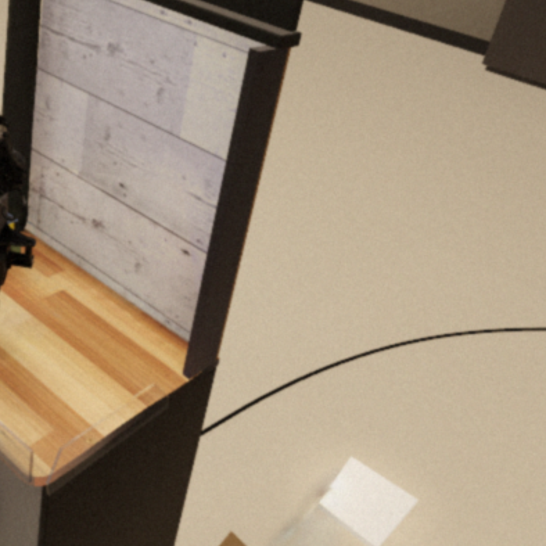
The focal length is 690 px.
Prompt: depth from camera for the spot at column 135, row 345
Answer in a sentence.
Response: The depth is 75.9 cm.

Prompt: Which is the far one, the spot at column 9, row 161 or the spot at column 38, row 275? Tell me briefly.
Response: the spot at column 38, row 275

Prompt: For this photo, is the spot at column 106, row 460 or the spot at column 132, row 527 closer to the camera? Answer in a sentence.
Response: The spot at column 106, row 460 is nearer the lens.

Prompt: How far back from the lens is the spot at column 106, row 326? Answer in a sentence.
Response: It's about 77.4 cm away.

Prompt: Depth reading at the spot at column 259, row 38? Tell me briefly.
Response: Depth: 57.3 cm.

